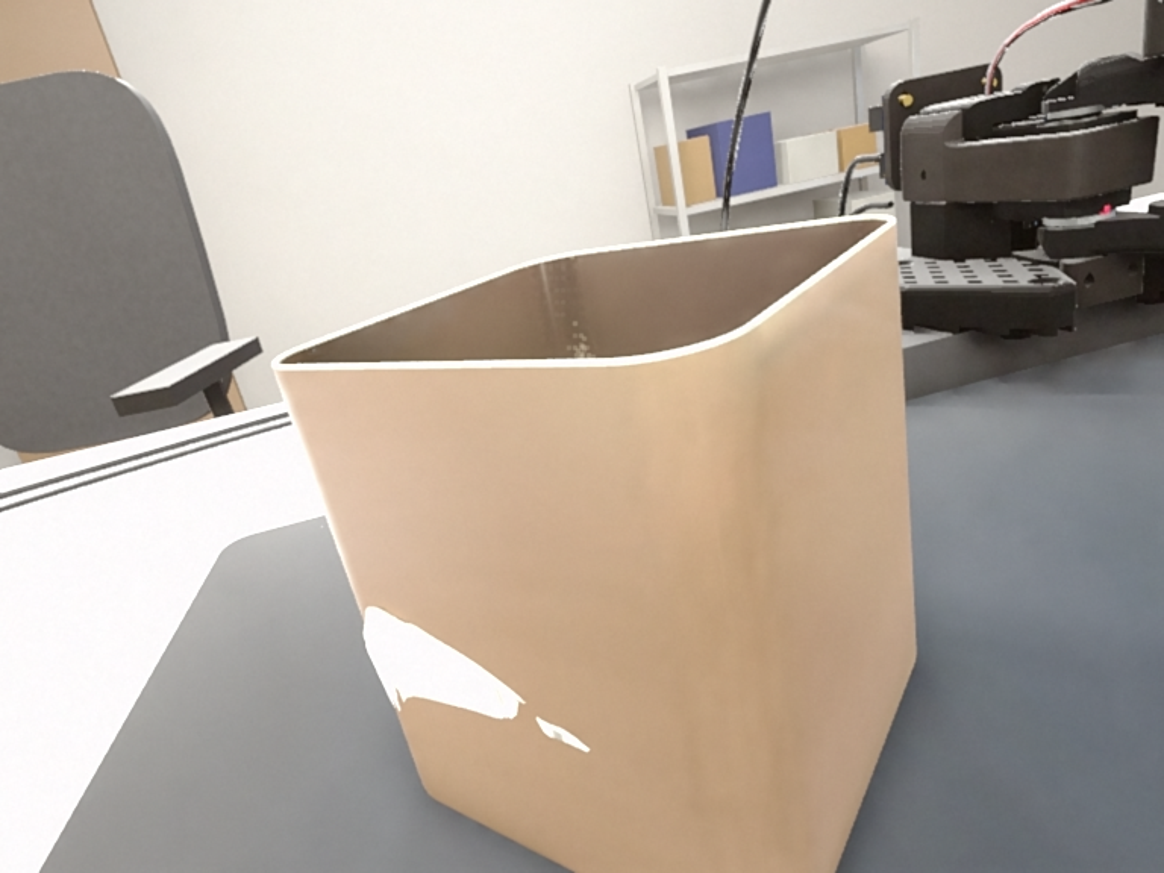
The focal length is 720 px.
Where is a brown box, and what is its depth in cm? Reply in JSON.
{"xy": [558, 472], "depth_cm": 7.7}
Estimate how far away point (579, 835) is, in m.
0.104
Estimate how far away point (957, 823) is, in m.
0.105
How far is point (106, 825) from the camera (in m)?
0.137
